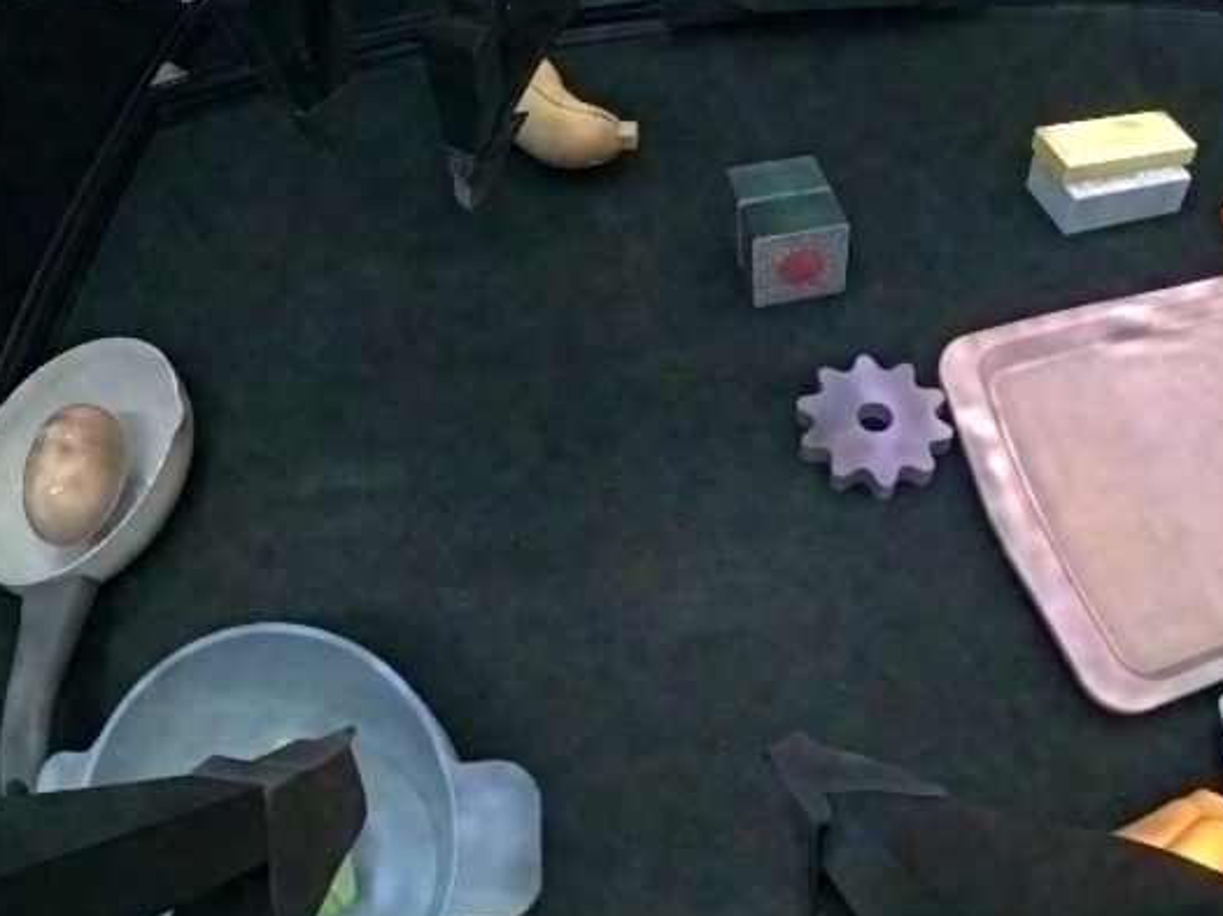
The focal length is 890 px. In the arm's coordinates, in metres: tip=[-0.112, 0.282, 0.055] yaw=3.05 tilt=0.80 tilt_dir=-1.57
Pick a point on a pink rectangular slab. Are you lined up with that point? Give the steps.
Pink rectangular slab: pixel (1177, 495)
Spot straight below the gripper: (652, 868)
Gap right in the image ≈ 0.185 m
Gap up in the image ≈ 0.110 m
Image right, in the arm's axes = (cos(yaw), sin(yaw)) = (cos(3.05), sin(3.05)) = (-0.996, 0.091)
Image up, in the arm's axes = (-sin(yaw), cos(yaw)) = (-0.091, -0.996)
Move = gap right * image right + gap up * image up = 0.185 * (-0.996, 0.091) + 0.110 * (-0.091, -0.996) = (-0.194, -0.093) m
Target = tip + move = (-0.112, 0.282) + (-0.194, -0.093) = (-0.306, 0.189) m
Distance to move = sqrt((-0.194)^2 + (-0.093)^2) = 0.215 m
Lined up (within 0.02 m)? 0.215 >= 0.02, so no
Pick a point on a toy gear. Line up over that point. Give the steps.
Toy gear: pixel (858, 455)
Spot straight below the gripper: (652, 868)
Gap right in the image ≈ 0.069 m
Gap up in the image ≈ 0.129 m
Image right, in the arm's axes = (cos(yaw), sin(yaw)) = (cos(3.05), sin(3.05)) = (-0.996, 0.091)
Image up, in the arm's axes = (-sin(yaw), cos(yaw)) = (-0.091, -0.996)
Move = gap right * image right + gap up * image up = 0.069 * (-0.996, 0.091) + 0.129 * (-0.091, -0.996) = (-0.080, -0.122) m
Target = tip + move = (-0.112, 0.282) + (-0.080, -0.122) = (-0.192, 0.160) m
Distance to move = sqrt((-0.080)^2 + (-0.122)^2) = 0.146 m
Lined up to begin with (within 0.02 m)? 0.146 >= 0.02, so no
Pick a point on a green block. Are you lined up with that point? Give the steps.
Green block: pixel (797, 229)
Spot straight below the gripper: (652, 868)
Gap right in the image ≈ 0.055 m
Gap up in the image ≈ 0.209 m
Image right, in the arm's axes = (cos(yaw), sin(yaw)) = (cos(3.05), sin(3.05)) = (-0.996, 0.091)
Image up, in the arm's axes = (-sin(yaw), cos(yaw)) = (-0.091, -0.996)
Move = gap right * image right + gap up * image up = 0.055 * (-0.996, 0.091) + 0.209 * (-0.091, -0.996) = (-0.074, -0.203) m
Target = tip + move = (-0.112, 0.282) + (-0.074, -0.203) = (-0.186, 0.079) m
Distance to move = sqrt((-0.074)^2 + (-0.203)^2) = 0.216 m
Lined up (within 0.02 m)? 0.216 >= 0.02, so no
